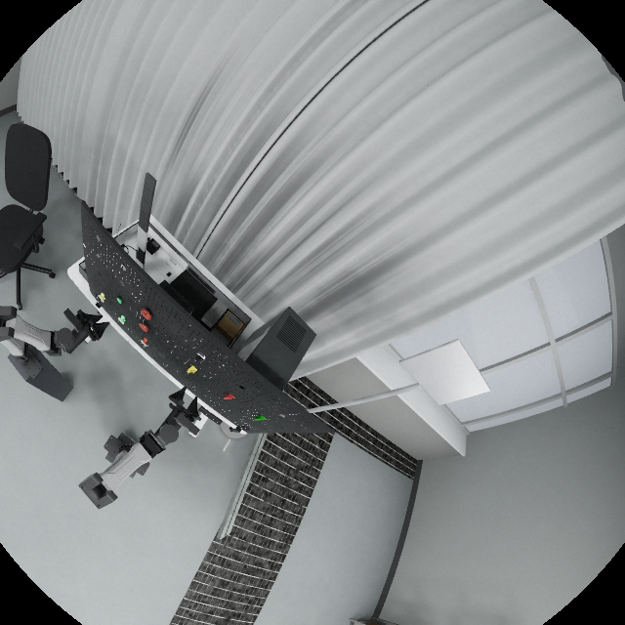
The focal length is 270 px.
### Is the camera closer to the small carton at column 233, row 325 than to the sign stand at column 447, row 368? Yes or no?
no

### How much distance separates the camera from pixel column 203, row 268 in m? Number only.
1.39

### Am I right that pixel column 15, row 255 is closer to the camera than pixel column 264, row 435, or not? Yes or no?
yes

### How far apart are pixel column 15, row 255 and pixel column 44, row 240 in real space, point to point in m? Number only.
0.65

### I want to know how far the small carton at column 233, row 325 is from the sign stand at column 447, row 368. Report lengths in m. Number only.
1.01

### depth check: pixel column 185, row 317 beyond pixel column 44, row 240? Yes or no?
no

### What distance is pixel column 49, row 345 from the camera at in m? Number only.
0.57

